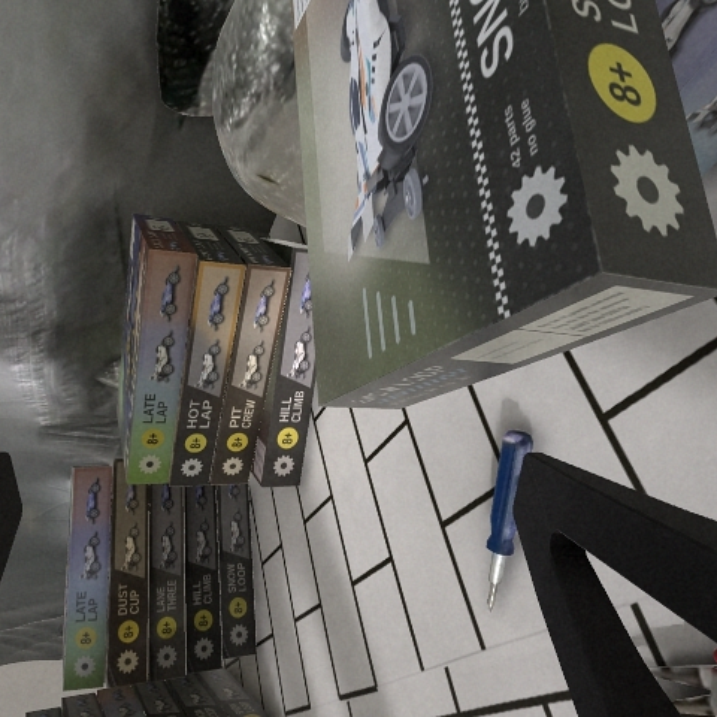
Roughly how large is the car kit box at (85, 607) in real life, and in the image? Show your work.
Actual size ≈ 22.9 cm
Endpoints: (82, 688), (91, 464)
Apparent size = sqrt((91 - 82)^2 + (688 - 464)^2) = 224 px
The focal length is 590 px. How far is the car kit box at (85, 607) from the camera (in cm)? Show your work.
Depth = focal length * actual size / apparent size = 590 * 22.9 / 224 = 60.3 cm
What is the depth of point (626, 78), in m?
0.137
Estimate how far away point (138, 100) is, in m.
0.553
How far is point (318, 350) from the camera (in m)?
0.243
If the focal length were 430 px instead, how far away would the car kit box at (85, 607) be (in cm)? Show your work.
Depth = focal length * actual size / apparent size = 430 * 22.9 / 224 = 44.0 cm
